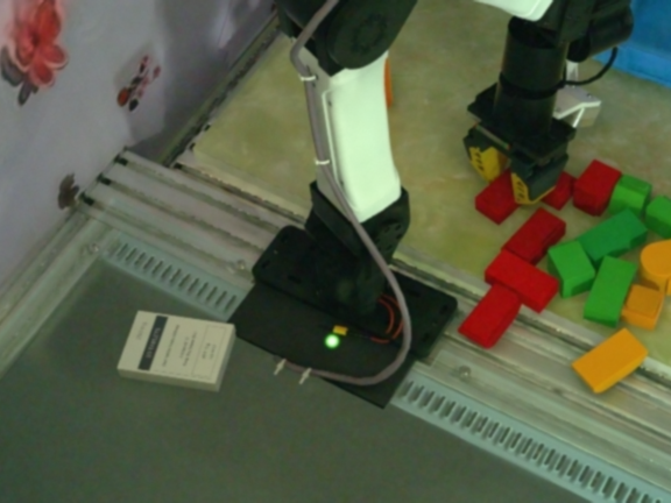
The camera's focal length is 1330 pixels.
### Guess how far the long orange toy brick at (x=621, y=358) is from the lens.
The camera is separated from the long orange toy brick at (x=621, y=358) by 1.20 meters.

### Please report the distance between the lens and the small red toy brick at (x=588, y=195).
The z-distance from the camera to the small red toy brick at (x=588, y=195) is 1.30 meters.

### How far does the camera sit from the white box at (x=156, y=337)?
The distance from the camera to the white box at (x=156, y=337) is 1.27 meters.

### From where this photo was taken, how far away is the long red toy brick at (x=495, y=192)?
Looking through the camera, the long red toy brick at (x=495, y=192) is about 1.32 meters away.

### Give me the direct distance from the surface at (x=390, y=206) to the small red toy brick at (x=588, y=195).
As the crow flies, the surface at (x=390, y=206) to the small red toy brick at (x=588, y=195) is 0.24 meters.

